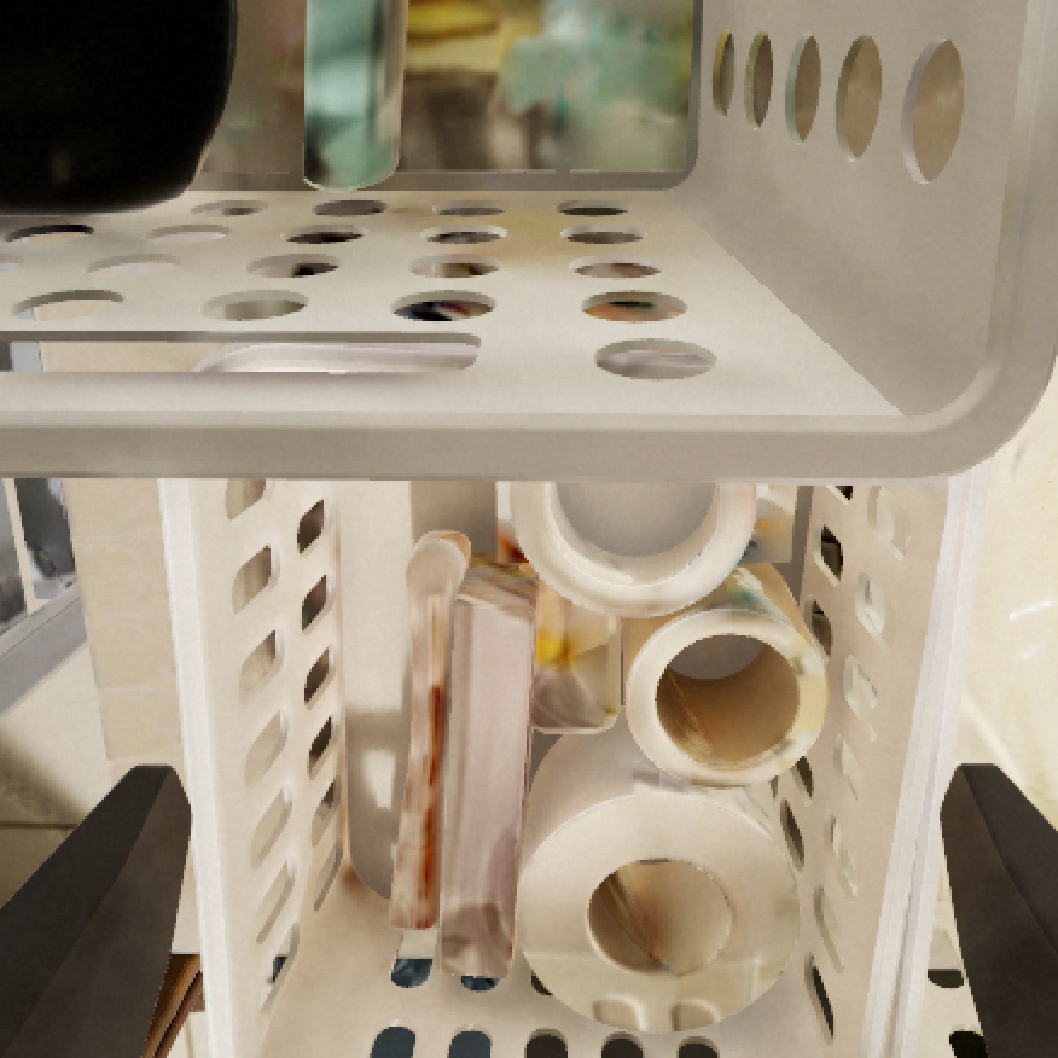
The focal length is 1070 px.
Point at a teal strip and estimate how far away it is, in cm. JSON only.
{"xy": [339, 47], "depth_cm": 17.2}
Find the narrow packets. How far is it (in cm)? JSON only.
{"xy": [448, 863], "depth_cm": 23.2}
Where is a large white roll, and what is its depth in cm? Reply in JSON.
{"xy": [571, 904], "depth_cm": 22.4}
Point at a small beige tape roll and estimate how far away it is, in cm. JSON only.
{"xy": [771, 704], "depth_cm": 22.6}
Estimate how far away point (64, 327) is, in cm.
14.0
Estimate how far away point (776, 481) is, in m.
0.115
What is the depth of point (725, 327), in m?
0.139
